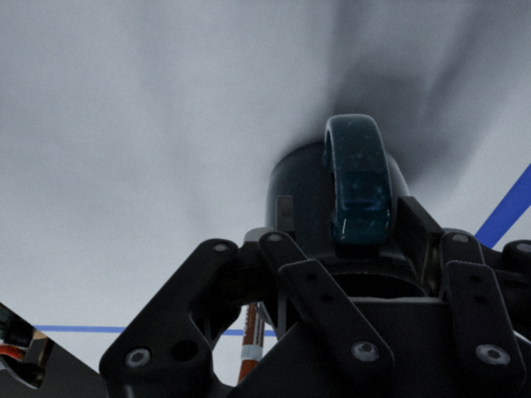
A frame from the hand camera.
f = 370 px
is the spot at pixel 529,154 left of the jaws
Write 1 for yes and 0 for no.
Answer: 0
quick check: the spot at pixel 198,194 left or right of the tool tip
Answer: left
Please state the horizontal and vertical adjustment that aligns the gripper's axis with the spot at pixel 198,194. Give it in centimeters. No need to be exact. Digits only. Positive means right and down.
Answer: (-9, 3)
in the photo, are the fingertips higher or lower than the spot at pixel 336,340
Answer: higher
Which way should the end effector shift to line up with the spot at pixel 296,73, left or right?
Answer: left
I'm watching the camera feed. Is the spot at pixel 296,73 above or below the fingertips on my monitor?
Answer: above
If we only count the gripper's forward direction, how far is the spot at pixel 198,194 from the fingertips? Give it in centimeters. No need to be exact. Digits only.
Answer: 10
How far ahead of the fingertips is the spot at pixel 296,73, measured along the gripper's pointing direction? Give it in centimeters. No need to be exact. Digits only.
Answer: 5
